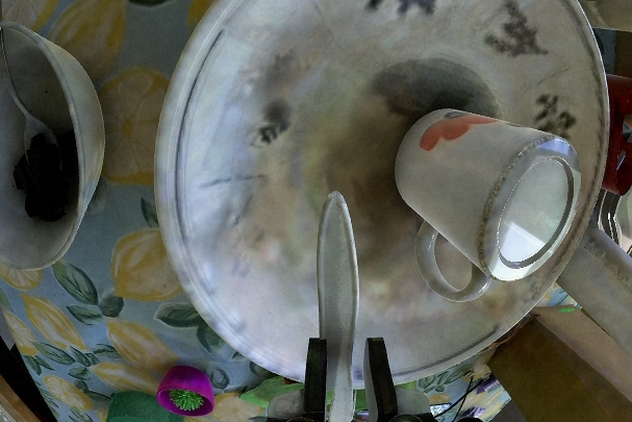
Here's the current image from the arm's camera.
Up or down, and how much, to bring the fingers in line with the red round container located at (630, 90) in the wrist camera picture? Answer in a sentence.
Looking through the wrist camera, the vertical separation between the gripper's forward line and the red round container located at (630, 90) is 12.2 centimetres up.
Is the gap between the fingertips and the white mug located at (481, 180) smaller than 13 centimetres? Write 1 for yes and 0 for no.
1
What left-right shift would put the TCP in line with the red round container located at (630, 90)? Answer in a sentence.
Laterally, the red round container located at (630, 90) lies away from the gripper tips by 25.8 centimetres right.
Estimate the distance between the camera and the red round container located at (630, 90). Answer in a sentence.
The estimated depth of the red round container located at (630, 90) from the camera is 17.3 centimetres.
